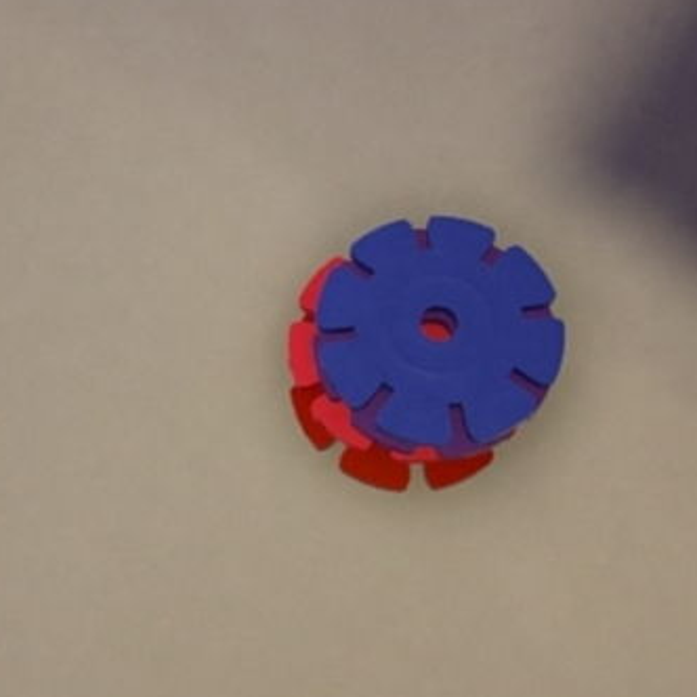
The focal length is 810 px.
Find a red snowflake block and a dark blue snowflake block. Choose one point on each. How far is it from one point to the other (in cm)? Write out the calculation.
Red snowflake block: pixel (374, 475), depth ≈ 10.5 cm
Dark blue snowflake block: pixel (486, 349), depth ≈ 10.5 cm
Offset in the image plane ≈ 2.2 cm
Depth offset = 10.5 − 10.5 = 0.0 cm
Distance = √(offset in the image plane² + depth offset²) = √(2.2² + 0.0²) = 2.2 cm
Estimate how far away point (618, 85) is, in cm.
13.4
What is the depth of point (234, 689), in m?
0.10
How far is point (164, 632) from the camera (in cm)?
10.0
